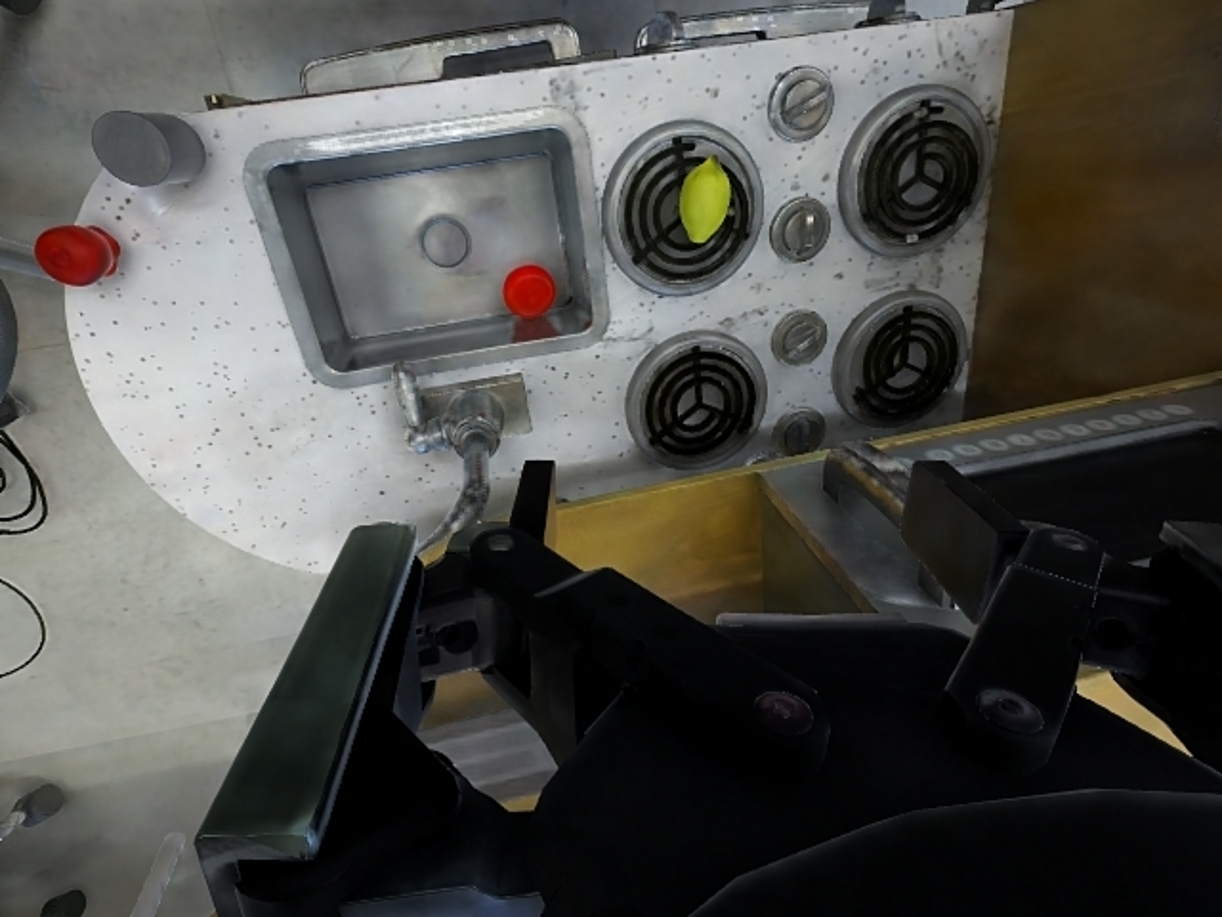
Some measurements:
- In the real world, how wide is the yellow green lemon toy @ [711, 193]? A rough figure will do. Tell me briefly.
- 4cm or so.
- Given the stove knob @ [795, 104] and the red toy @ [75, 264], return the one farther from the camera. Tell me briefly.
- the stove knob
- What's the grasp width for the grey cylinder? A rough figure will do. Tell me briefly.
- 4cm, roughly.
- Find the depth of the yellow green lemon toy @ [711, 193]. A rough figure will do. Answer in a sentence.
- The depth is 49cm.
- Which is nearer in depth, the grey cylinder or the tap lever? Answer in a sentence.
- The grey cylinder is closer.
